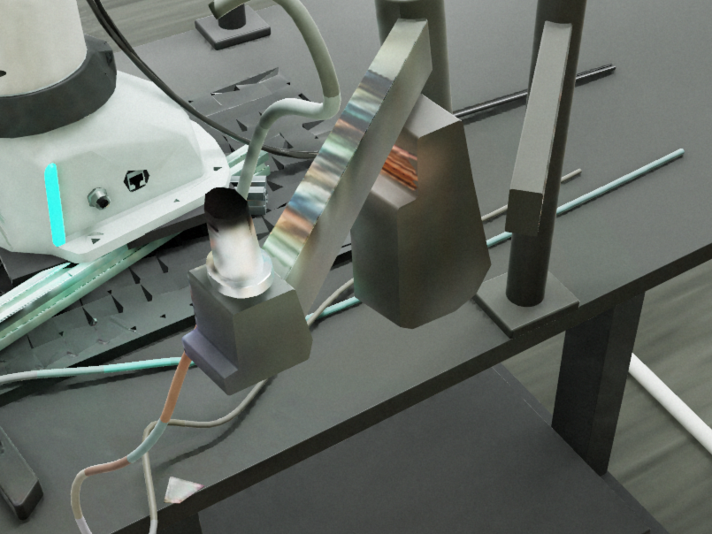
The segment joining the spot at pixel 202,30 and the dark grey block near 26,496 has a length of 651 mm.
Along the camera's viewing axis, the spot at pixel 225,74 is 1158 mm out.
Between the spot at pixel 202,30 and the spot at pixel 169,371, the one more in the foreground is the spot at pixel 169,371.
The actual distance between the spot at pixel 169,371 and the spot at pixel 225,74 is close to 440 mm.
